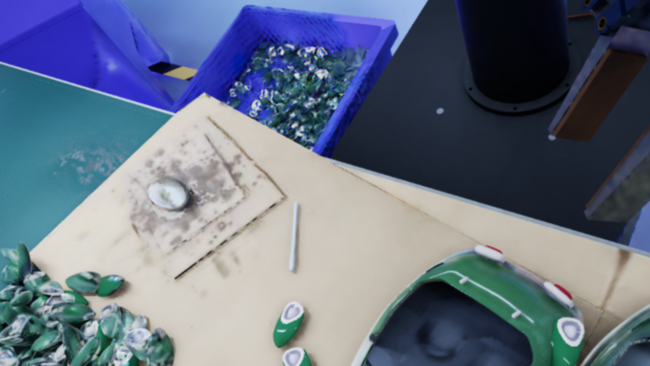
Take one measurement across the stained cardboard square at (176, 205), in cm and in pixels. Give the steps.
Physical size ≈ 13.1 cm
Opposite edges: (139, 233), (244, 155)
Size in pixels = sqrt((244 - 139)^2 + (233 - 155)^2) = 131 px
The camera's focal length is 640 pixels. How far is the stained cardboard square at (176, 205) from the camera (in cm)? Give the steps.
Depth = focal length * physical size / size in pixels = 640 * 13.1 / 131 = 64.0 cm
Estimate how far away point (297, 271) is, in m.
0.573
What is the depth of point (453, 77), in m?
1.106
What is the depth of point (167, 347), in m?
0.558
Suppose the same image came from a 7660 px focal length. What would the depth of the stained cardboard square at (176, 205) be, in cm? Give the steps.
Depth = focal length * physical size / size in pixels = 7660 * 13.1 / 131 = 766.0 cm
